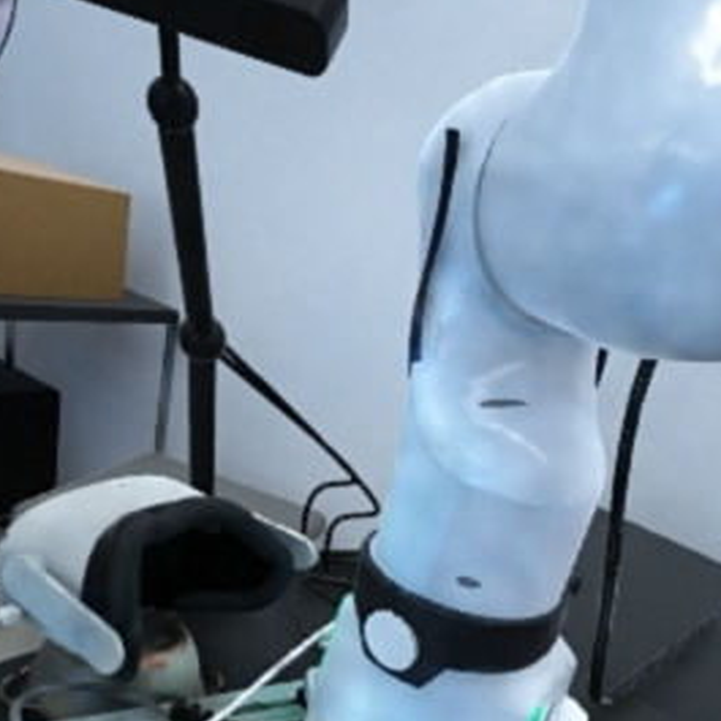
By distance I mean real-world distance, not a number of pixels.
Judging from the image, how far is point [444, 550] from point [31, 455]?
Measured in 3D, the distance from point [444, 550] to point [31, 455] is 198.3 cm.
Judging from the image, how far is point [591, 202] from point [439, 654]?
Measured in 3D, the distance from point [591, 202] to point [439, 654] is 21.9 cm.
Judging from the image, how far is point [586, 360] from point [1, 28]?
Measured in 3D, the distance from point [586, 360] to point [1, 28] is 28.0 cm.
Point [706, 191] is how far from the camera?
Point [706, 191] is at a depth of 24.0 cm.
